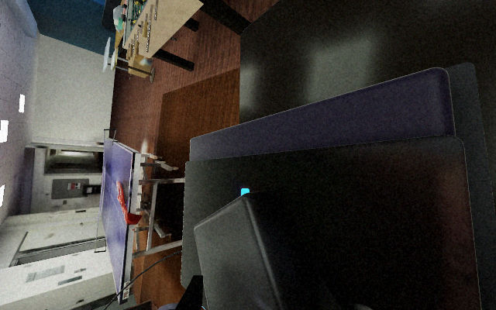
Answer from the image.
- How far left or right should I steer the arm to line up with the surface at (265, 222)? Use mm. Answer in JSON. Count left as positive.
- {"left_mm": -6}
- Measured only along the gripper's pointing direction, how far away from the fingertips is the surface at (265, 222)? Use mm. Answer in JSON.
- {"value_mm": 9}
- gripper to the surface at (413, 32): go left or go right? Answer in JSON.
- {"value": "right"}
